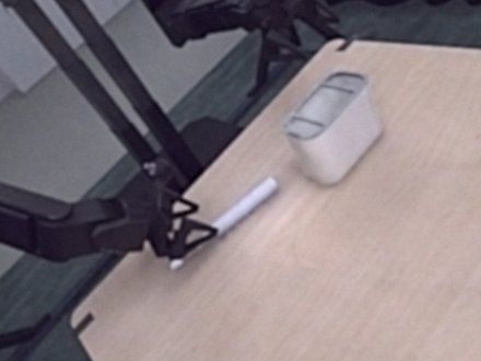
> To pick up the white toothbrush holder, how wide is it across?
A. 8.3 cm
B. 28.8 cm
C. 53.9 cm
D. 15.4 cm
D
